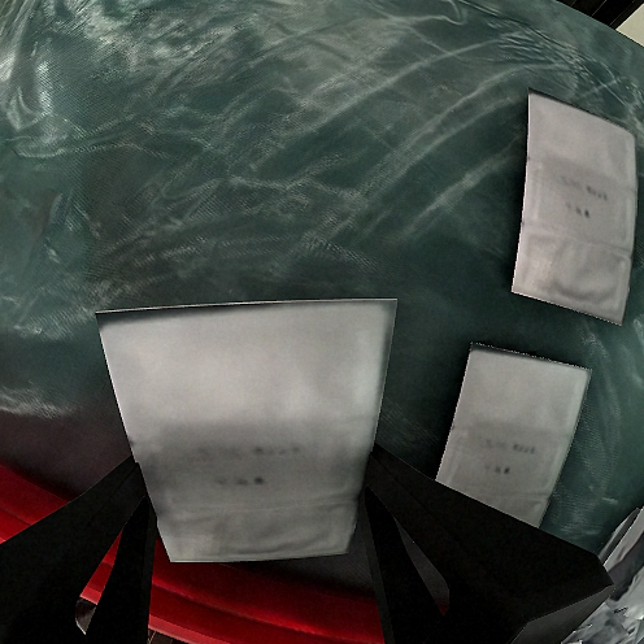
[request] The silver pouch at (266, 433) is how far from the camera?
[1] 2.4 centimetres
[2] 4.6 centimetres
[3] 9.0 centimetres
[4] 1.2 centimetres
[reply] 3
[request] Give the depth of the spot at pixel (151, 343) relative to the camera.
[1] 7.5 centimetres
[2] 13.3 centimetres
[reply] 1
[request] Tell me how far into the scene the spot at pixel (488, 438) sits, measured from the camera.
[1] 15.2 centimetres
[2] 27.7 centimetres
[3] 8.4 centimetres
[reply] 1
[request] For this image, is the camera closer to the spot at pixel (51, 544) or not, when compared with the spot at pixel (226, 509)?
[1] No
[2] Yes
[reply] 2
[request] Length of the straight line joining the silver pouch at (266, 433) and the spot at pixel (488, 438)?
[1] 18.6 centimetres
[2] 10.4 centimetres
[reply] 2
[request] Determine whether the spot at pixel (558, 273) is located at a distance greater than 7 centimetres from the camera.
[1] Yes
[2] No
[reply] 1
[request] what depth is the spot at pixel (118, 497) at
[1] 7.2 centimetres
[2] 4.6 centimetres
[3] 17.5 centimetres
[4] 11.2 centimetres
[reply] 1
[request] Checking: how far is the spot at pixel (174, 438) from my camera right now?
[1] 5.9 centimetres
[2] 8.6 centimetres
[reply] 2
